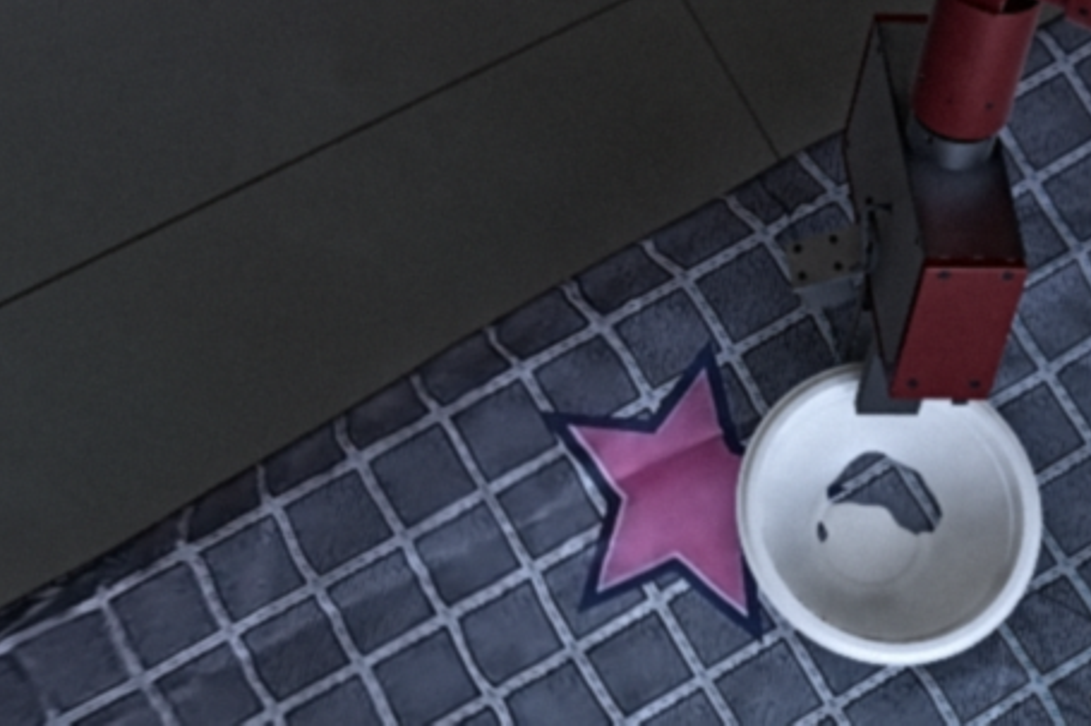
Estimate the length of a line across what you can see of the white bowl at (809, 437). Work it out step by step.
Real span: about 13.9 cm
Opposite edges: (738, 472), (1035, 567)
Span in pixels = sqrt((1035 - 738)^2 + (567 - 472)^2) = 312 px
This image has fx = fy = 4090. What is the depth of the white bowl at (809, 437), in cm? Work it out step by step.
Distance = focal length * real span / span in pixels = 4090 * 13.9 / 312 = 182.2 cm
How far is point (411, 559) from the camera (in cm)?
181.0
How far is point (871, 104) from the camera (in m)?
1.77
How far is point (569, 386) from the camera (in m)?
1.84
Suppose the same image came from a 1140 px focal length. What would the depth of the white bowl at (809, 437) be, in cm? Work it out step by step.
Distance = focal length * real span / span in pixels = 1140 * 13.9 / 312 = 50.8 cm
